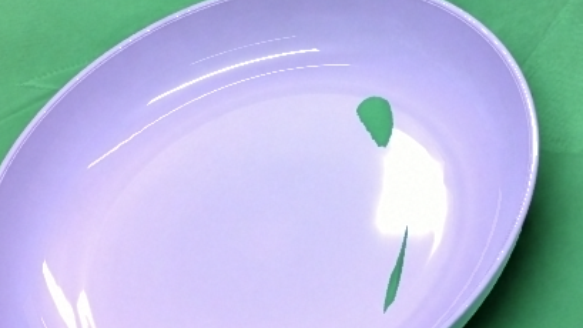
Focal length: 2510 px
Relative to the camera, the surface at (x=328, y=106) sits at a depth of 880 mm.
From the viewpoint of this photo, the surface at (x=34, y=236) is 873 mm away.
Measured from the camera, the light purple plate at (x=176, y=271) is 851 mm away.
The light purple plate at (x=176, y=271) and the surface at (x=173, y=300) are 12 mm apart.
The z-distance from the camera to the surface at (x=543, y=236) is 814 mm.
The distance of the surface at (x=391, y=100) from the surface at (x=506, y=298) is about 101 mm.
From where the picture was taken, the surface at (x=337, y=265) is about 829 mm away.
